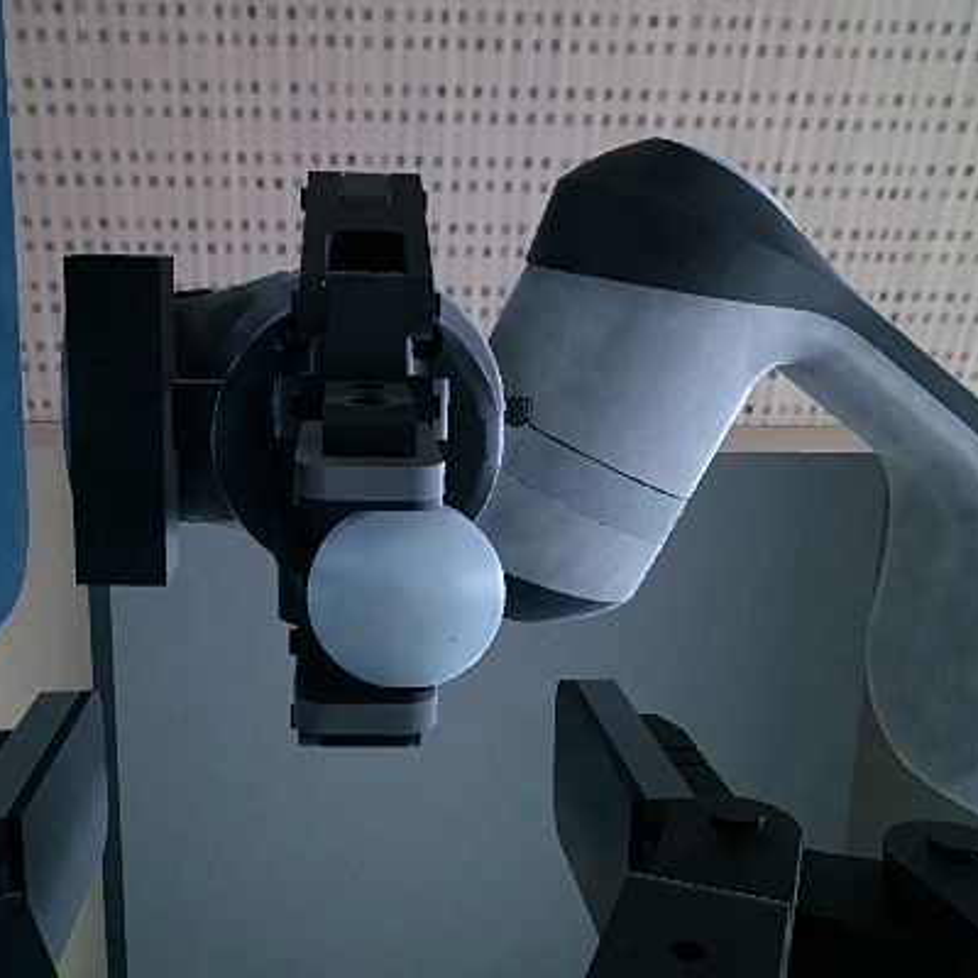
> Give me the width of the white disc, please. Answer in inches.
1.1 inches
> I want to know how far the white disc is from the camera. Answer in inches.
6.7 inches
